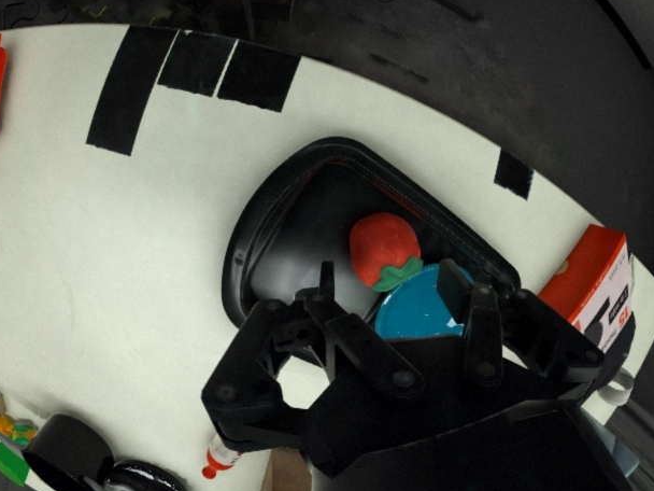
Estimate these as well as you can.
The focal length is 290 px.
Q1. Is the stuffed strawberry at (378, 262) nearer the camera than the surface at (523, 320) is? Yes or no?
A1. No.

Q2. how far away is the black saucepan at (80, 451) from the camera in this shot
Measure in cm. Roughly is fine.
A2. Roughly 19 cm.

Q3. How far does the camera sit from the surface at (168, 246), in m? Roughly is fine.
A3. Roughly 0.20 m.

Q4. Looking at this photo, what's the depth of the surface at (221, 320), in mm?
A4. Roughly 225 mm.

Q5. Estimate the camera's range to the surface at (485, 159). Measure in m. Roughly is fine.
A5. Roughly 0.22 m.

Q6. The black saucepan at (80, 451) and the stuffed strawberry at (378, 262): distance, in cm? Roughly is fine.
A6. Roughly 39 cm.

